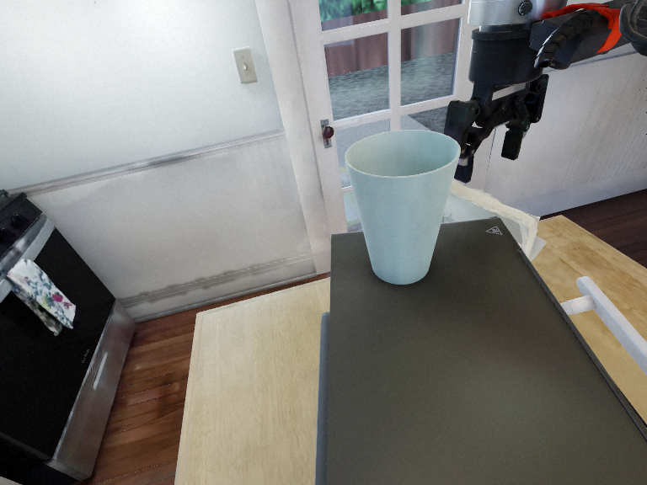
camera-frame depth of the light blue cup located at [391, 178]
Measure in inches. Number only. 8.8
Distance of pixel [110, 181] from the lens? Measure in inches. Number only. 54.1
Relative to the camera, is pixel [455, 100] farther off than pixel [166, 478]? no
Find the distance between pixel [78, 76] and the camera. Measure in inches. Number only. 44.8
